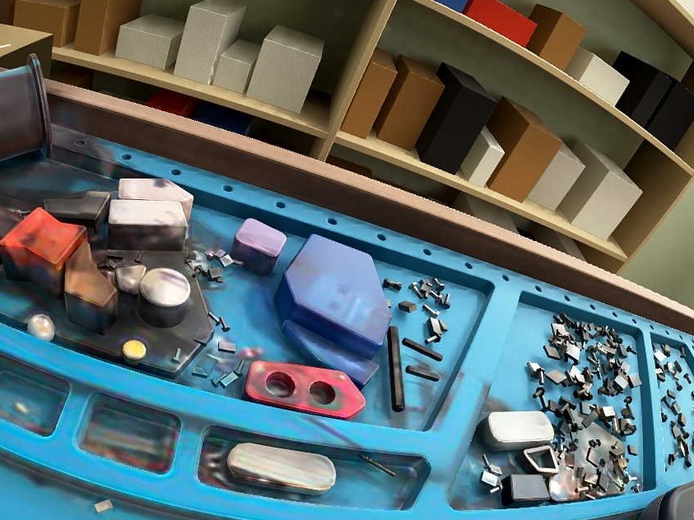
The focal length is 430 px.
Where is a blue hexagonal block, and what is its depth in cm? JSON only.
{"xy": [327, 284], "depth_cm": 9.2}
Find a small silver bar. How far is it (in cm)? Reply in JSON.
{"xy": [288, 467], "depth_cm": 6.3}
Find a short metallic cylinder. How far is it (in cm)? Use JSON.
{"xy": [168, 309], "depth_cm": 7.1}
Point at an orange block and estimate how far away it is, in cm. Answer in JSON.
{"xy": [31, 249], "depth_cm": 6.2}
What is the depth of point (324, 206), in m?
0.122
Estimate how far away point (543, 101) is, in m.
1.249
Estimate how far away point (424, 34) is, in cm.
113.3
